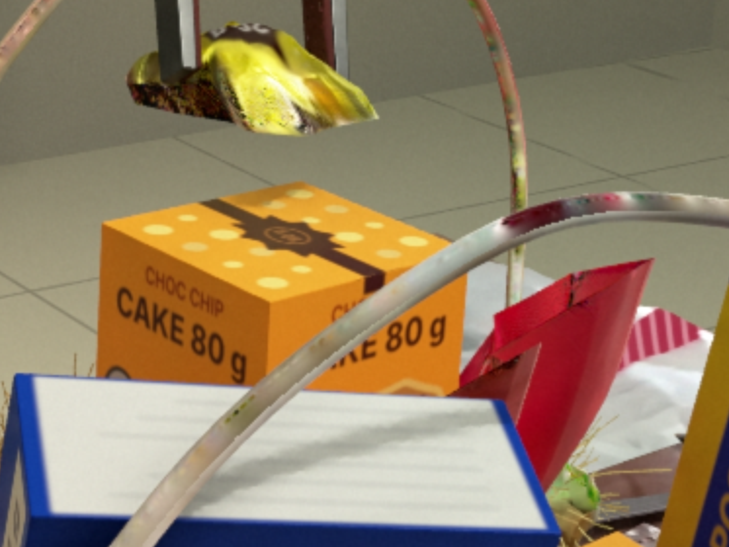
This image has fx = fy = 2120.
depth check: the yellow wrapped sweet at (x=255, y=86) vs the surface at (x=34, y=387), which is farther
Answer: the yellow wrapped sweet at (x=255, y=86)
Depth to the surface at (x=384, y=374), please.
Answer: around 67.1cm
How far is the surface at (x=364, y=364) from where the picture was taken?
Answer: around 66.3cm
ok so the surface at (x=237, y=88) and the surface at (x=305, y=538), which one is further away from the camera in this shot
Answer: the surface at (x=237, y=88)
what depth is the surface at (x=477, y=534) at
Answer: around 37.8cm
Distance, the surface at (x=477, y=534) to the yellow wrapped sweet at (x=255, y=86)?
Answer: around 34.1cm
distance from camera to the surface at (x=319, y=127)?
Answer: around 69.6cm
